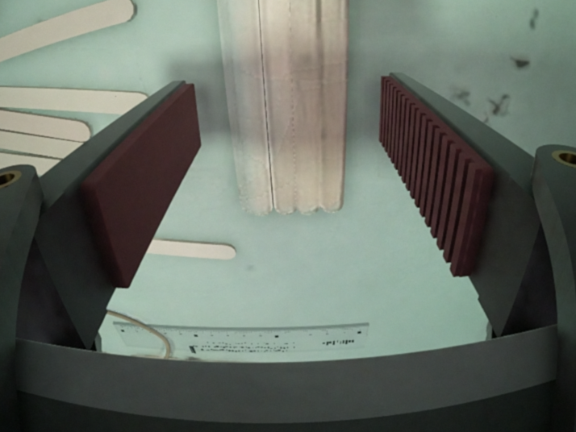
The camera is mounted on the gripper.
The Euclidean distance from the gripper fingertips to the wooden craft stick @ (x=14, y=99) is 12 cm.
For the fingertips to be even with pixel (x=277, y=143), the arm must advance 2 cm.
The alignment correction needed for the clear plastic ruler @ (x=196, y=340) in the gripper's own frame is 6 cm left and 16 cm down.
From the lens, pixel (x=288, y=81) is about 14 cm away.
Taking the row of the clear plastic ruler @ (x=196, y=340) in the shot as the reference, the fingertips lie above it.
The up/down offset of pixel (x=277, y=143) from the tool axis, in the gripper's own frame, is 2 cm down.
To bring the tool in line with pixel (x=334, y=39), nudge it right.
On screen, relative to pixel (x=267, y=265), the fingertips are higher.
